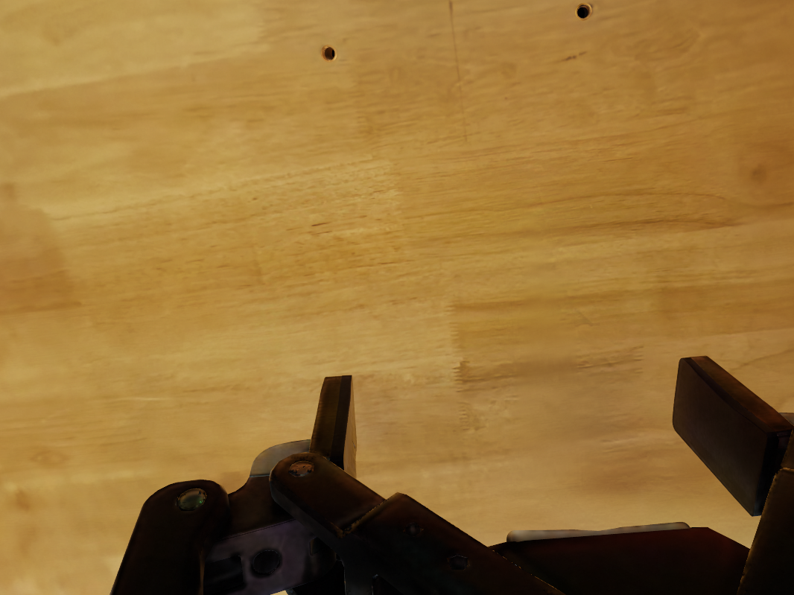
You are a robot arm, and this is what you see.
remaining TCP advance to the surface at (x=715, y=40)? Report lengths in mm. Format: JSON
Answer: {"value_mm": 232}
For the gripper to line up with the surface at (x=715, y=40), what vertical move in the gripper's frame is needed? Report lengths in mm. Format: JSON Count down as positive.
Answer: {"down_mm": -104}
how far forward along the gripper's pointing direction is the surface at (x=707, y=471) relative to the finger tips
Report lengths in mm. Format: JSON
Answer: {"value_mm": 222}
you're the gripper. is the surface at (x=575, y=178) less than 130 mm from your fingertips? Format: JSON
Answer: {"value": false}
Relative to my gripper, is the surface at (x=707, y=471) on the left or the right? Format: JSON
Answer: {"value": "right"}
